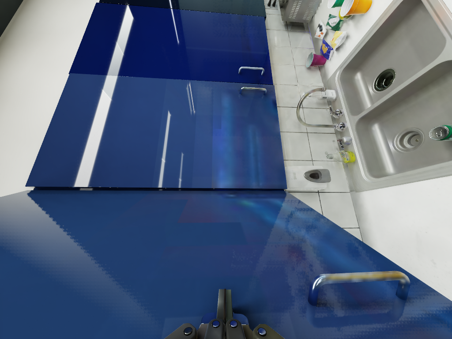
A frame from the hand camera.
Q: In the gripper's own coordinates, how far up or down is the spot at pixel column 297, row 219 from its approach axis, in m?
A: The gripper should go 0.041 m up.
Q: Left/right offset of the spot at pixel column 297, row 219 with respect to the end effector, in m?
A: Something like 0.158 m right.
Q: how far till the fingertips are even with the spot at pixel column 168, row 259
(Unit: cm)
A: About 6.2 cm, forward only.
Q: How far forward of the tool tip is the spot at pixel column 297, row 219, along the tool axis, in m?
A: Roughly 0.184 m ahead of the tips.
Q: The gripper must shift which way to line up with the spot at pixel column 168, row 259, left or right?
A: Left, no doubt.
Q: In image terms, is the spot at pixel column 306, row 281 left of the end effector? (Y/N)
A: N.
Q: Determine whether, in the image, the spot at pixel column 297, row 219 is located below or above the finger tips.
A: In the image, the spot at pixel column 297, row 219 is above the finger tips.
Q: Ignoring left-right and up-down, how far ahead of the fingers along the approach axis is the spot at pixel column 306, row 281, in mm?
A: It's 34 mm.
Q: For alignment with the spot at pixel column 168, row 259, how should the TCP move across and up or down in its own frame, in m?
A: You'd move 0.078 m left and 0.010 m up.
